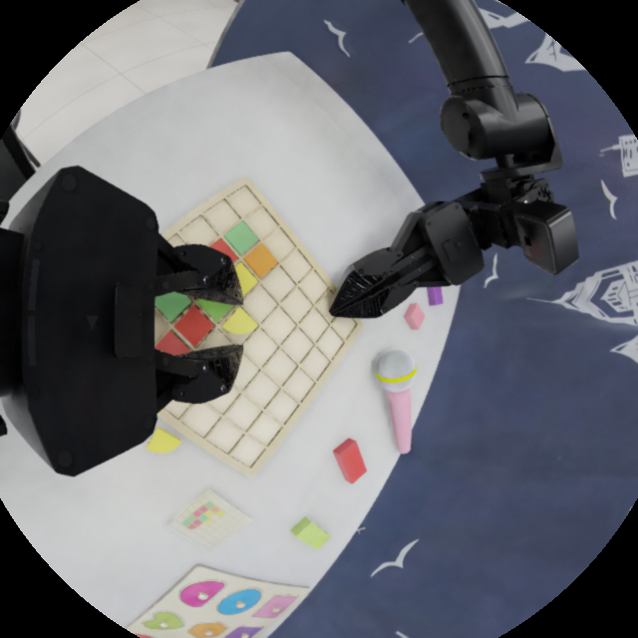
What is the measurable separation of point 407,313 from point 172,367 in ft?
1.08

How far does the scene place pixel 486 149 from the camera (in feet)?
0.55

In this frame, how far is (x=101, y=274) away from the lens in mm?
50

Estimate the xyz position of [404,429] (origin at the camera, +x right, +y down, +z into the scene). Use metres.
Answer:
(0.119, 0.154, 0.317)

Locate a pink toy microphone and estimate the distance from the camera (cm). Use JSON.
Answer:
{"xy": [389, 370], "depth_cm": 28.7}

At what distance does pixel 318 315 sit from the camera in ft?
0.89

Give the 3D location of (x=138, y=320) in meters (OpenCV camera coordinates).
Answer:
(-0.055, 0.000, 0.063)

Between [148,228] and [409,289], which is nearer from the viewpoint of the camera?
[148,228]

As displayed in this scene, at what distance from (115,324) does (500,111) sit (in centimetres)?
31.7

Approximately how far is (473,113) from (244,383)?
13.16 inches

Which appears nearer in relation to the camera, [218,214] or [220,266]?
[220,266]

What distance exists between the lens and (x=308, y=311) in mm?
262

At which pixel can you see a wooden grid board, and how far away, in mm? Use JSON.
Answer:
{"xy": [298, 354], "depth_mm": 254}

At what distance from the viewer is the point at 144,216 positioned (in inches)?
2.51

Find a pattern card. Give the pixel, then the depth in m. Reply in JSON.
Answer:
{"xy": [198, 518], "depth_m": 0.178}

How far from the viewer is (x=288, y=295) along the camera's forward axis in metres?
0.25

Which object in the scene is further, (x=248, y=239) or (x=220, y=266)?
(x=248, y=239)

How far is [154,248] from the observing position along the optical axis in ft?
0.23

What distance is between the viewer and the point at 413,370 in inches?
11.35
